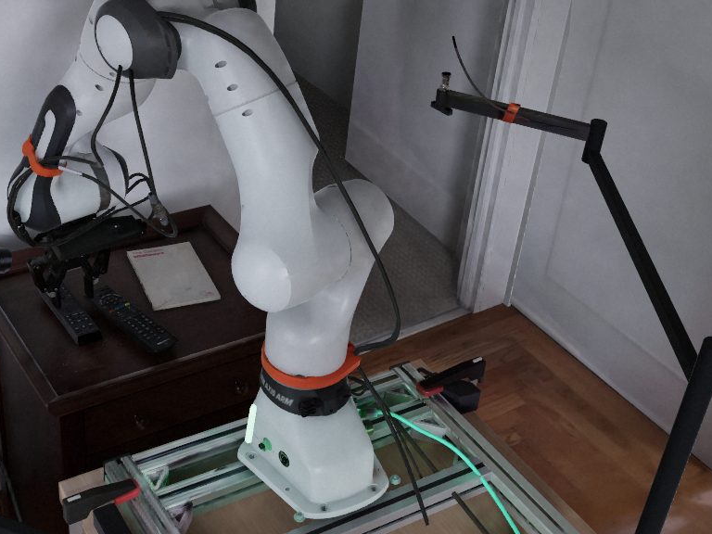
How long would a straight line from the black remote seen at (132, 315) to the white book seen at (187, 284) be? Tell me briefly.
About 0.15m.
How long would a straight line from the surface at (663, 104) to the surface at (9, 482) be? Tell me briefly.
About 1.67m.
How long would a straight line from the surface at (288, 511) to the surface at (222, 292) be? Tell me briefly.
About 0.60m.
How long would a straight line from the surface at (19, 134) to the surface at (527, 425) be? Tell me briefly.
About 1.46m.
Of the white book seen at (187, 284) and the surface at (663, 104), which one is farther from the camera? Tell me briefly.
The surface at (663, 104) is further.
Report the depth value at the surface at (288, 511). Tell me briefly.
1.50m, roughly.
